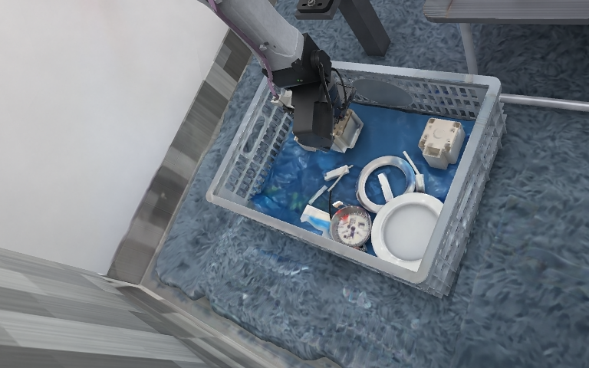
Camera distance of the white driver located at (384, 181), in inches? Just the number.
34.6
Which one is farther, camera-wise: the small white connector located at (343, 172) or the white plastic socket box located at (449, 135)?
small white connector
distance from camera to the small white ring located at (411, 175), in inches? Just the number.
33.5
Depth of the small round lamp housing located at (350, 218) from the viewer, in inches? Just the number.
34.9
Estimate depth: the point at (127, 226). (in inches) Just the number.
42.9
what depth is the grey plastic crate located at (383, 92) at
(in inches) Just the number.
35.1
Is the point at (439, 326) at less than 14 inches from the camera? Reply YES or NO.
NO.
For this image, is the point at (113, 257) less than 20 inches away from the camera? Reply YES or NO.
NO.
